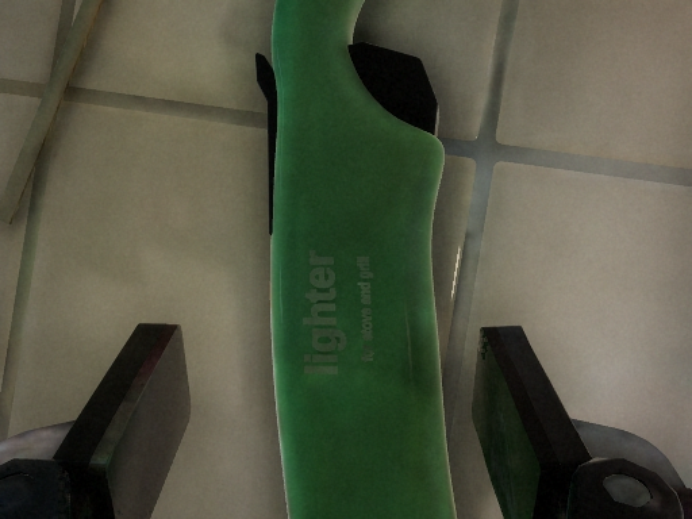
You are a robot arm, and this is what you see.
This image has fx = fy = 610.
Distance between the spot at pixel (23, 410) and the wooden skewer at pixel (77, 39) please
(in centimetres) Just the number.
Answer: 10
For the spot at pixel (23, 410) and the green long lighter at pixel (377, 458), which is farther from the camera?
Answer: spot at pixel (23, 410)
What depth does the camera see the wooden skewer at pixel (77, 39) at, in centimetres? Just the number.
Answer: 16
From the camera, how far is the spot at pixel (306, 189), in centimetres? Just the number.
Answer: 12
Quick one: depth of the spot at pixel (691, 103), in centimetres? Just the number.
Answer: 14
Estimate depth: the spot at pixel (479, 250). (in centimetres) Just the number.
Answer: 14
